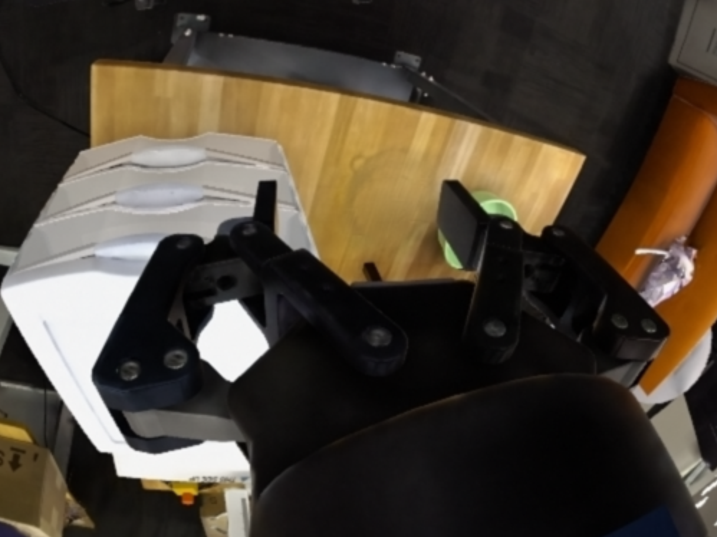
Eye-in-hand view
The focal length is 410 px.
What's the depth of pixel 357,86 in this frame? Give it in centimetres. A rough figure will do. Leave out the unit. 117
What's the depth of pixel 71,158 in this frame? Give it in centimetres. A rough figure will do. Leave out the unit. 106
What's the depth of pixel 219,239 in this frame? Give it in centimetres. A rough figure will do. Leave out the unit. 12
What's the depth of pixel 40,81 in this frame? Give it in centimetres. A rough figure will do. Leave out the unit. 86
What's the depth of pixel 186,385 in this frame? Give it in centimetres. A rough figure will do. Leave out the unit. 7
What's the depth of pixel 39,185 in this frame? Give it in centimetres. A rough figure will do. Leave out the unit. 108
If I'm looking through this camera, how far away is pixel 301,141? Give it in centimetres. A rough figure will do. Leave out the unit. 55
